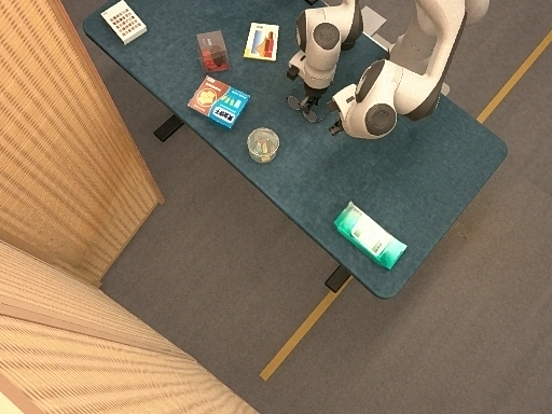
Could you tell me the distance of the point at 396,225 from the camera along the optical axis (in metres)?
1.432

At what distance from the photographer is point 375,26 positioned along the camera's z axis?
5.695 ft

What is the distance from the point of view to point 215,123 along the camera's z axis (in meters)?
1.510

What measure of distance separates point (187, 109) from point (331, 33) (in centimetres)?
58.5

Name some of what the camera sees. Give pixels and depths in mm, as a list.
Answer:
- book [266,46]: 1619 mm

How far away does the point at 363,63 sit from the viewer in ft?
5.337

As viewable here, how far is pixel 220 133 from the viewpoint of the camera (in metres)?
1.508

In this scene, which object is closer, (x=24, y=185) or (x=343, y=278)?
(x=24, y=185)

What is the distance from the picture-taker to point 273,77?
1.589 m

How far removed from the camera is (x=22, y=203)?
4.129 feet

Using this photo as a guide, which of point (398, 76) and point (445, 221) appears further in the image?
point (445, 221)

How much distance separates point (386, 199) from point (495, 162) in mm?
401

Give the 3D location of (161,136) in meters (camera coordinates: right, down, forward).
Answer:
(-0.571, -0.351, 2.290)

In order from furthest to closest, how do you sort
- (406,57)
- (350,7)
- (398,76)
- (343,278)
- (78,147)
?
(343,278) → (406,57) → (78,147) → (350,7) → (398,76)

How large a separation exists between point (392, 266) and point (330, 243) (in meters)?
0.200

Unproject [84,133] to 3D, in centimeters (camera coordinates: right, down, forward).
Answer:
(-56.3, -21.7, 135.4)

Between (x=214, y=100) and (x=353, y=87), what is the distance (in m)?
0.540

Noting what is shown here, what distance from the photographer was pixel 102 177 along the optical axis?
158.2cm
